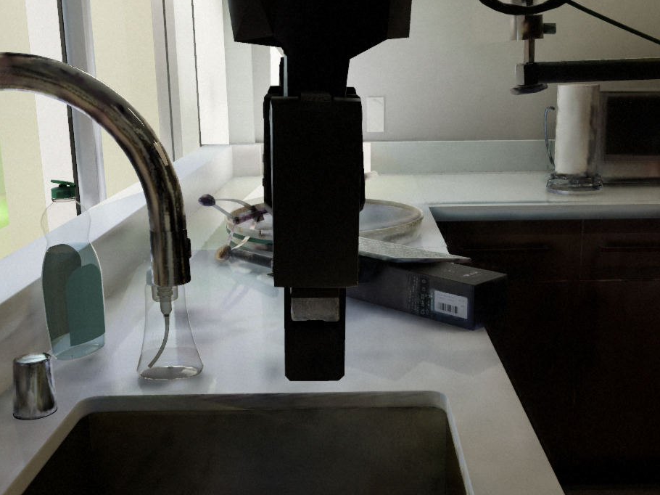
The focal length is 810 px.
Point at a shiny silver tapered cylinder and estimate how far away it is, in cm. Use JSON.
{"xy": [38, 383], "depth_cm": 87.4}
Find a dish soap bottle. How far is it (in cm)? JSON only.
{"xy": [61, 226], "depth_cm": 101.2}
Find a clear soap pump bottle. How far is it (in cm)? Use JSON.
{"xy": [170, 318], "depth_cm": 96.7}
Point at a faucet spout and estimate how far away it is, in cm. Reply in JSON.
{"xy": [160, 199], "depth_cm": 58.7}
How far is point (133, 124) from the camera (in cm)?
57.7
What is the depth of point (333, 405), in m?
0.945
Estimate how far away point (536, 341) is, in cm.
223.9
